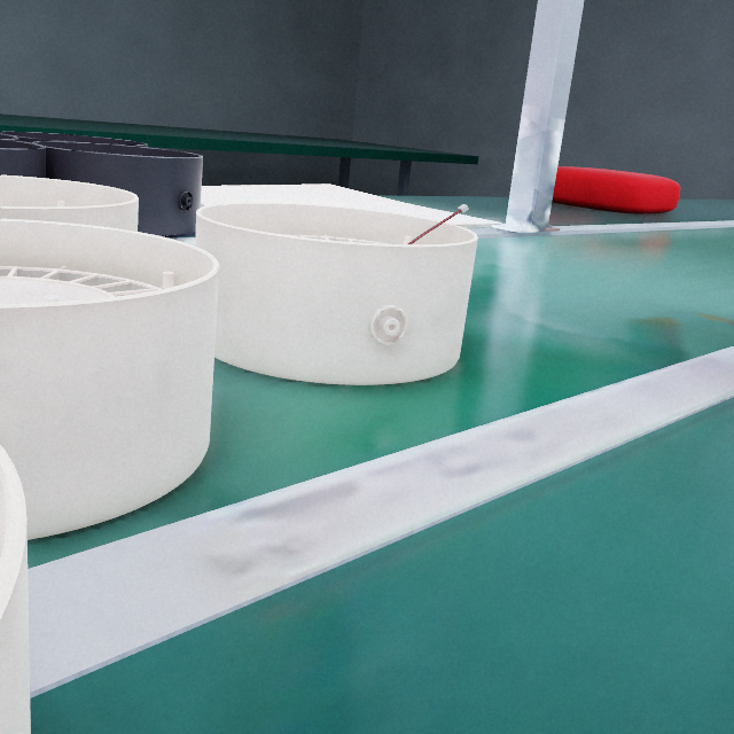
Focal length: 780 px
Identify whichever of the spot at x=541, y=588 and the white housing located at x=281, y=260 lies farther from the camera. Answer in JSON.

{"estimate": "white housing located at x=281, y=260"}

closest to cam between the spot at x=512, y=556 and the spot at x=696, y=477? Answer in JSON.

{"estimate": "spot at x=512, y=556"}

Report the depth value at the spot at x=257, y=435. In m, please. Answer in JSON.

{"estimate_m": 0.288}

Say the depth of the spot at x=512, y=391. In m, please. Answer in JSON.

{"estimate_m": 0.366}

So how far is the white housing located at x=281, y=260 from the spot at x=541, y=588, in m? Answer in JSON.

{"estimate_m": 0.189}

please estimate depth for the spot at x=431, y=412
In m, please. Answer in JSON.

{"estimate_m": 0.329}

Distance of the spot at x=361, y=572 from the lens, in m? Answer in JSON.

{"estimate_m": 0.196}

